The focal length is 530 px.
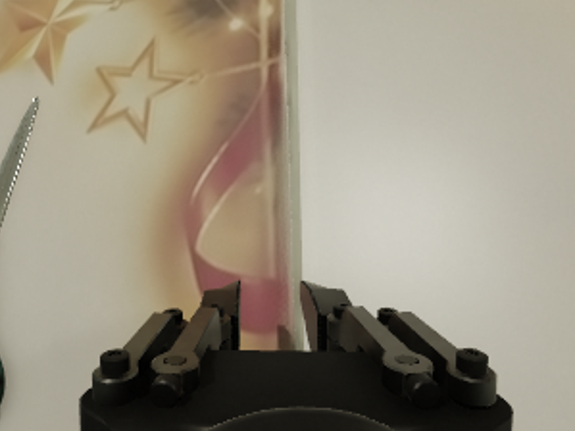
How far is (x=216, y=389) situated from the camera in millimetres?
122

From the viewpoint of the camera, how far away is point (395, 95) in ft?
0.938

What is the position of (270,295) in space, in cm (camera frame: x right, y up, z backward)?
(-1.1, -4.0, -27.7)

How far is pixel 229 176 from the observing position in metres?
0.302

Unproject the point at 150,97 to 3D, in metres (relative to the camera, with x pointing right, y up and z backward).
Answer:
(-0.091, 0.078, -0.334)

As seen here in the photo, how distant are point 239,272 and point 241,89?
110mm

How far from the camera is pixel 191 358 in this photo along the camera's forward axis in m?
0.123

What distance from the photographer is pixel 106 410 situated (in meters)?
0.111

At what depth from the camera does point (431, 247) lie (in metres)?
0.261

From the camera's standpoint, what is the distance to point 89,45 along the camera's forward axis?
1.199 feet

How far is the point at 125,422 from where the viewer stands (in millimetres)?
108

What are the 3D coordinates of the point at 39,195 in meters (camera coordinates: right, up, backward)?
(-0.168, 0.014, -0.341)

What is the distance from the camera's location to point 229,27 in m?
0.330
